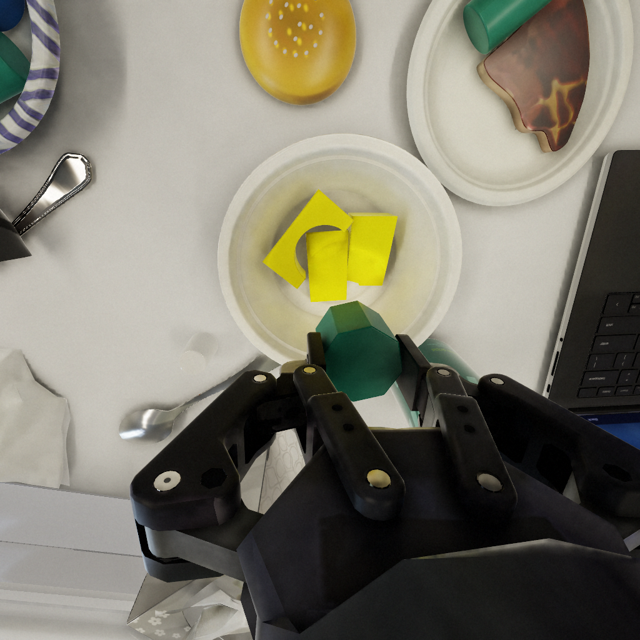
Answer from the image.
The distance from the camera to the silver spoon at 148,432 exceeds that to the yellow arch block at 308,218 by 8.0 cm.
Between the spot at 541,495 and the silver utensil at 79,174, the nearer to the camera turns out to be the spot at 541,495.
The spot at 482,386 is at a depth of 12.4 cm.
The camera's distance to the spot at 214,496 comes out to 7.3 cm.
From where the picture was taken, the spot at 83,321 is about 27.1 cm away.
The spot at 140,240 sits 25.2 cm from the camera.
The depth of the spot at 277,305 is 25.6 cm.
The picture puts the spot at 31,435 at a depth of 28.0 cm.
